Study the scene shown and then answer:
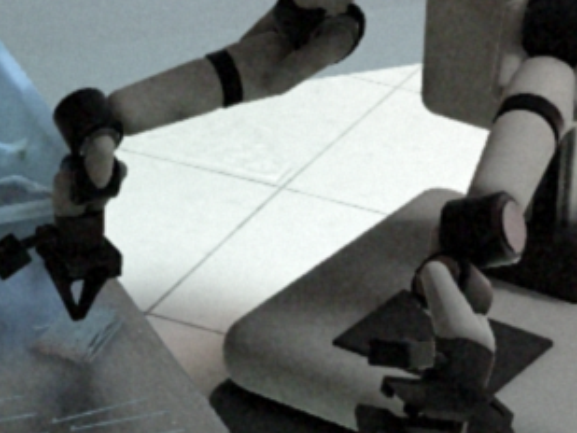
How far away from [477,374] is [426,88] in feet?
2.360

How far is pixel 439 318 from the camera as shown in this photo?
7.782ft

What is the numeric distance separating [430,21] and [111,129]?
1.194ft

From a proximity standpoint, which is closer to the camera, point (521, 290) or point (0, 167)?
point (521, 290)

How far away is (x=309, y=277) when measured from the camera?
320.6 cm

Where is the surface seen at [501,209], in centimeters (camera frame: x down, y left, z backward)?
(-0.6, -18.5, -240.6)

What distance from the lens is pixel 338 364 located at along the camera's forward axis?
304.4cm

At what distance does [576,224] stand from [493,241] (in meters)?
0.773

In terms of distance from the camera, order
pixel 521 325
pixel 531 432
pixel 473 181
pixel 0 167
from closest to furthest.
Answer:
pixel 473 181
pixel 531 432
pixel 521 325
pixel 0 167

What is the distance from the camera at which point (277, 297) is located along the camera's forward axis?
3.161 metres

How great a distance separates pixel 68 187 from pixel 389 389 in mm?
742

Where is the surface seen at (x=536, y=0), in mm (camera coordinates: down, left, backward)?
(-201, -232, -2587)

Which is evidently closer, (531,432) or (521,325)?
(531,432)

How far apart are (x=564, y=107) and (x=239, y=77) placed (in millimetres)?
578

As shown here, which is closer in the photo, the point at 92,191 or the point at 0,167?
the point at 92,191

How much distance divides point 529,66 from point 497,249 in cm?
25.0

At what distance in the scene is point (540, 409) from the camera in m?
2.958

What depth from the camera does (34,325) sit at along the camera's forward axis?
3.134 metres

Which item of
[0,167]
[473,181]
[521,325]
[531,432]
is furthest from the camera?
[0,167]

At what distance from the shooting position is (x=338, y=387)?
3.037 m

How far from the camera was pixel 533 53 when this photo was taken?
8.528 feet

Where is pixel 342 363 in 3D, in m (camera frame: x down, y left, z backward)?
(0.161, -0.059, -3.043)

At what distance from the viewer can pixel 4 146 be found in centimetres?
347.3
